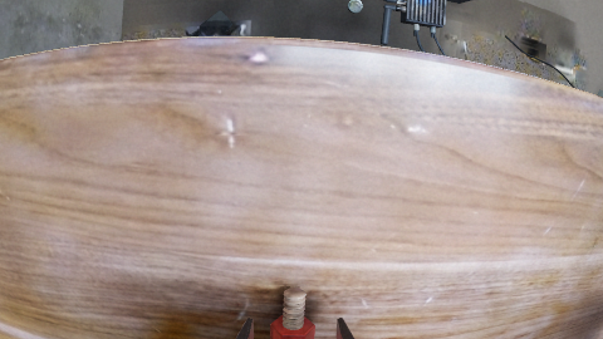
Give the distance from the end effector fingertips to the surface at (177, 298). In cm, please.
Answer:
roughly 7.2 cm
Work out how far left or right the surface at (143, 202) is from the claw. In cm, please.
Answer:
left: 7.7 cm
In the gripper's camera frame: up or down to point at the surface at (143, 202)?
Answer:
up
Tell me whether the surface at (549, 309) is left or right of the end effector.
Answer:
right
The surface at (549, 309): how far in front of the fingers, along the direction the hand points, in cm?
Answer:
roughly 2.4 cm
